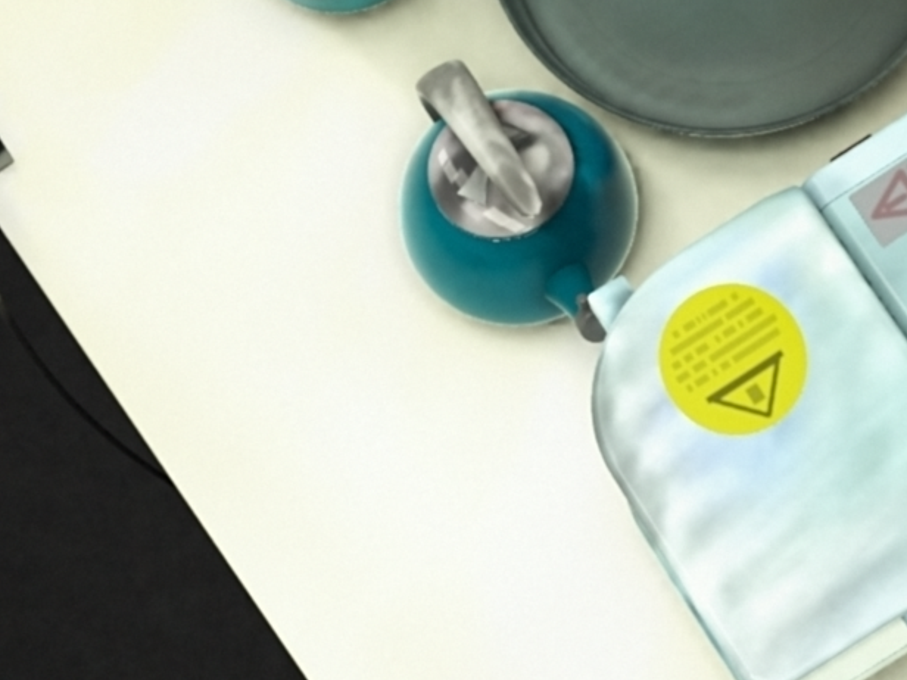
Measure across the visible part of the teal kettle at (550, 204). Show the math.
True span ≈ 11.9 cm
Edges: (401, 177), (636, 221)
Apparent span = √((636 - 401)² + (221 - 177)²) = 239 px
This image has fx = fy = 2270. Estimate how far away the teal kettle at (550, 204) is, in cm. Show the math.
Depth = focal length · true span / apparent span = 2270 · 11.9 / 239 = 113.0 cm
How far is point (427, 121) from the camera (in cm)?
118.9
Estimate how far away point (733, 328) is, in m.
0.929
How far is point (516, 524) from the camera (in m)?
1.136
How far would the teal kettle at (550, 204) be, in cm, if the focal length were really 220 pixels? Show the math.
Depth = focal length · true span / apparent span = 220 · 11.9 / 239 = 11.0 cm
